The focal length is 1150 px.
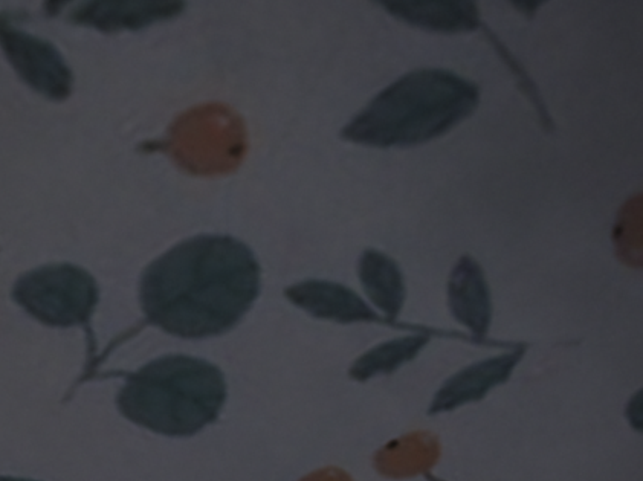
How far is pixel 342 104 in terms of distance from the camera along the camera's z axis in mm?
297

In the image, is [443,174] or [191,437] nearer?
[443,174]

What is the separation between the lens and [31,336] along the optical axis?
32.6 cm

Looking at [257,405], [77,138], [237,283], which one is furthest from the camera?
[257,405]

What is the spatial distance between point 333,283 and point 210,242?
0.037m

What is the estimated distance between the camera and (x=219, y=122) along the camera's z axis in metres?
0.298

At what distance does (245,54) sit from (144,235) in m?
0.059

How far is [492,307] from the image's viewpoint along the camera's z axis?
0.334 m

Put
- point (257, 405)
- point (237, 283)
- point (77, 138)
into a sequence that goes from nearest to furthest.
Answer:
point (77, 138) → point (237, 283) → point (257, 405)

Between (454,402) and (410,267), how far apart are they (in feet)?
0.169

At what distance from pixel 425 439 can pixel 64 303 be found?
0.390 feet

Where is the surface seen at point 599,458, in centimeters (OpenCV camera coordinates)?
(8.9, 7.0, 36.9)

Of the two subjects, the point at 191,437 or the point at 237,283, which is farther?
the point at 191,437

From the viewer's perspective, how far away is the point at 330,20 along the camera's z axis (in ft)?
0.939

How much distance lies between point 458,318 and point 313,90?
8.4 centimetres

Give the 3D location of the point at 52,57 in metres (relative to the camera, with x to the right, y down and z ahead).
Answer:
(-0.066, -0.045, 0.285)

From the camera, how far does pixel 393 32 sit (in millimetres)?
289

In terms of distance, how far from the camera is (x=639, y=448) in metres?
0.368

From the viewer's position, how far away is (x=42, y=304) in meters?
0.321

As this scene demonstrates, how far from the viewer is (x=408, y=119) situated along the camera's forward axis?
30.1 centimetres

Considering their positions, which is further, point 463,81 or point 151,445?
point 151,445

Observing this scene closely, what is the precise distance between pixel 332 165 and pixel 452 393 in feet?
0.286

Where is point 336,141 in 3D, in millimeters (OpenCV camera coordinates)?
(4, -26, 303)
